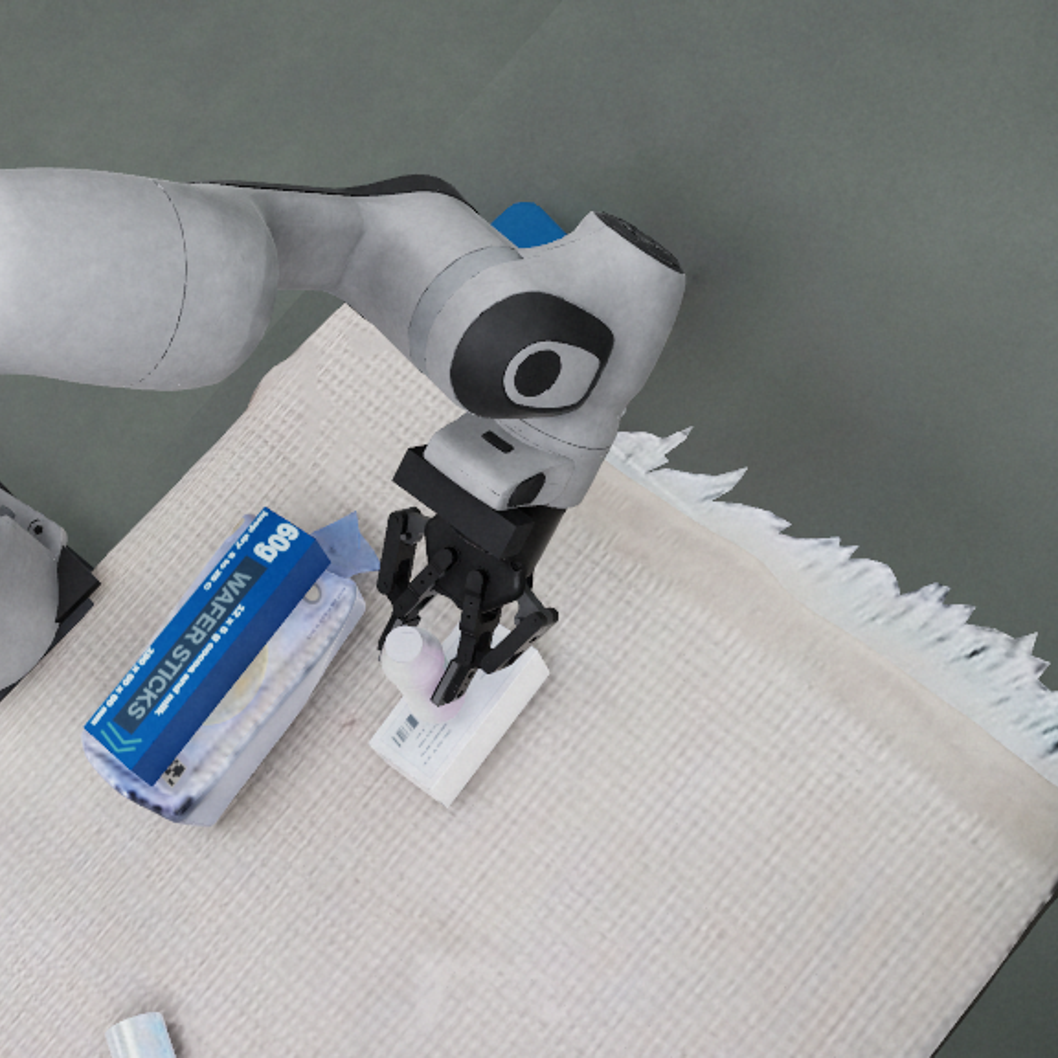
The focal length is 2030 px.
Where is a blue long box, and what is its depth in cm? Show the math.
Location: (155, 686)
Edges: (116, 758), (299, 529)
Size in pixels = sqrt((299 - 116)^2 + (758 - 529)^2) = 293 px
Real size: about 20.7 cm
Depth = focal length * real size / size in pixels = 2030 * 20.7 / 293 = 143.4 cm
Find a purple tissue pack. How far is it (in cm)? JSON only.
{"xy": [320, 629], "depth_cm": 148.1}
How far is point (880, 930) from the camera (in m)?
1.405
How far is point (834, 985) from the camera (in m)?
1.398
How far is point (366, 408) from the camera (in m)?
1.626
